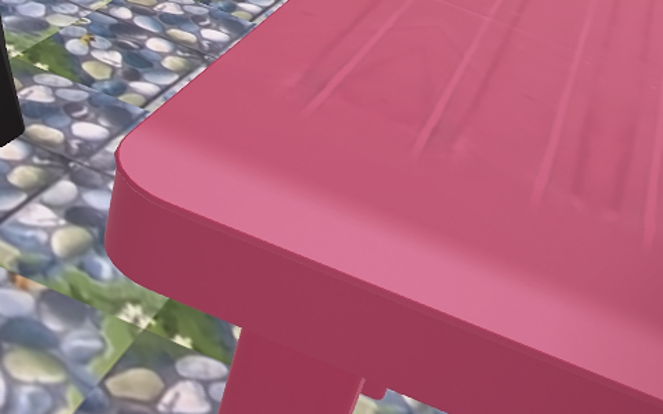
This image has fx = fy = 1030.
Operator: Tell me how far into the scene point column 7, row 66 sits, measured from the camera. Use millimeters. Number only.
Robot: 442
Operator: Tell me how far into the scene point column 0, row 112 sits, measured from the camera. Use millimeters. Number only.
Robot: 445
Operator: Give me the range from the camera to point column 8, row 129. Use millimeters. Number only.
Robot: 447
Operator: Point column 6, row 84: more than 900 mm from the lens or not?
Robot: no
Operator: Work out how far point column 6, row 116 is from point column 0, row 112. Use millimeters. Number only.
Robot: 3
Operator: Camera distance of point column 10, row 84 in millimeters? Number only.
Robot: 442
